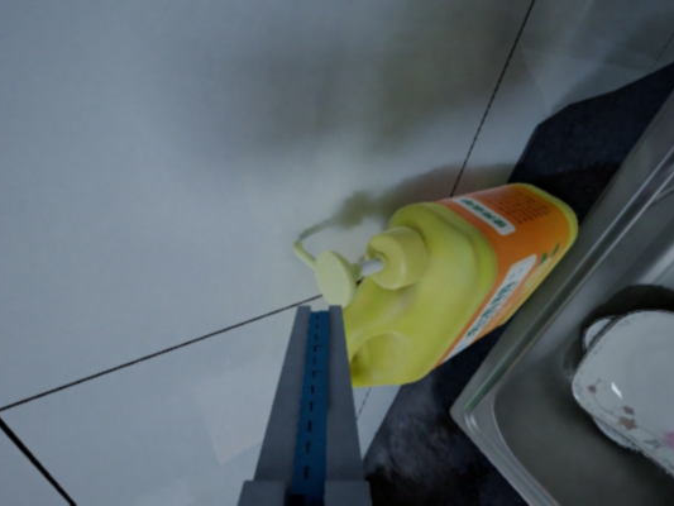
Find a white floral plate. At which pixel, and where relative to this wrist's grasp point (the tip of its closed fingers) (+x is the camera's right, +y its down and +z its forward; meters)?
[593,328], offset (0.332, 0.073, 0.321)

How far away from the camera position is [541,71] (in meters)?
0.25

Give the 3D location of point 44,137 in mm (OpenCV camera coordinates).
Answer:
(-94, -37, 102)

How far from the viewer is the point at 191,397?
22.4cm

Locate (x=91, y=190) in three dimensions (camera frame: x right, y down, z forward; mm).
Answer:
(-91, -23, 118)

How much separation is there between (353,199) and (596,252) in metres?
0.23

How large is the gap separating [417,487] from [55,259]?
2.126ft

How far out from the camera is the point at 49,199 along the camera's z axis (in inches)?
4.42

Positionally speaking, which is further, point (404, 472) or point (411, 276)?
point (404, 472)

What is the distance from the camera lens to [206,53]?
11.5cm

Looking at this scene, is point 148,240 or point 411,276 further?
point 411,276

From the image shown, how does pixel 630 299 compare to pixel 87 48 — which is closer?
pixel 87 48

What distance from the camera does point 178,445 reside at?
0.25m

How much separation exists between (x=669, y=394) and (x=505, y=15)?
464 millimetres

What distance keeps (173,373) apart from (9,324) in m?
0.09

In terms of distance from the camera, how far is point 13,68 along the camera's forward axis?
0.296ft

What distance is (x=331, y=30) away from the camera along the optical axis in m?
0.14

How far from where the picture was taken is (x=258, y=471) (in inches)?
1.94
